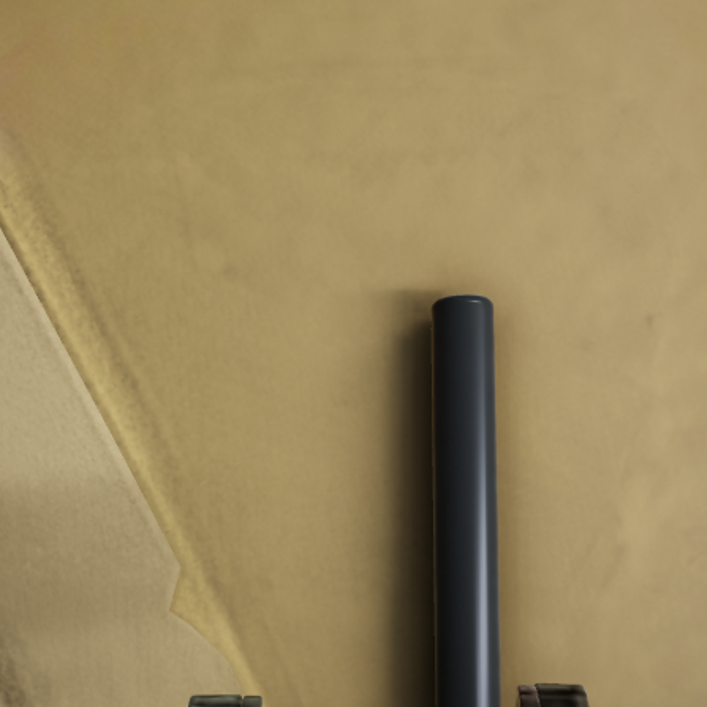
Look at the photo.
Straight-line distance, the surface at (334,185) to the surface at (465,540)?
Answer:
Around 6.5 cm
Compute the depth of the surface at (325,524) in camera coordinates.
Answer:
Around 17.5 cm
Please tell me the depth of the surface at (154,680) as seen from the camera.
Answer:
Around 17.4 cm
How far is the surface at (465,540) from where the picture was taken?
Answer:
Around 16.3 cm
